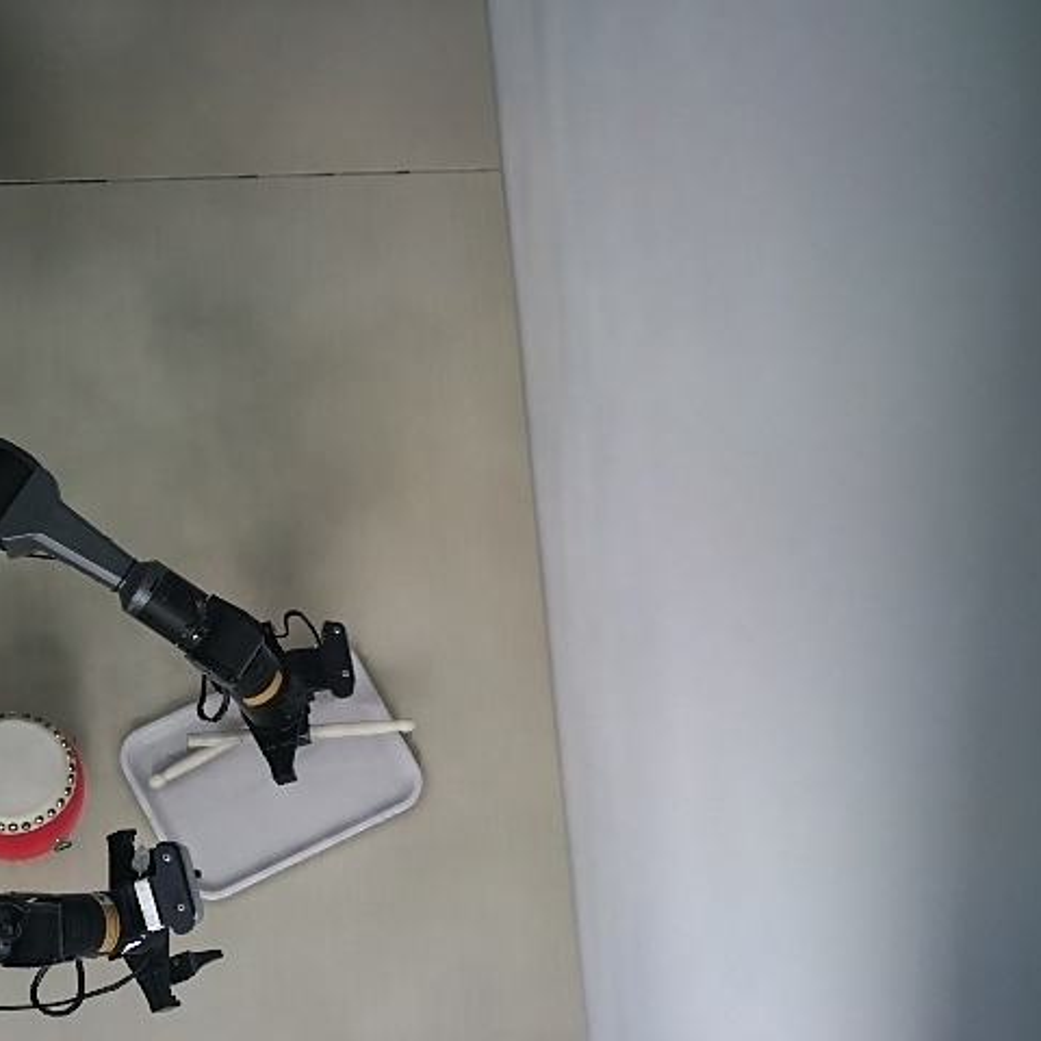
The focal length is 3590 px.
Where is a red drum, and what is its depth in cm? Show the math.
Position in the image: (42, 788)
Edges: (15, 711), (15, 862)
Span in the image = 862 − 711 = 151 px
Real span ≈ 14.7 cm
Depth = focal length × real span / span in the image = 3590 × 14.7 / 151 = 349.5 cm
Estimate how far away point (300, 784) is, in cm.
358.6
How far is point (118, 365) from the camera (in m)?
3.76
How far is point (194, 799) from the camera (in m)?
3.57
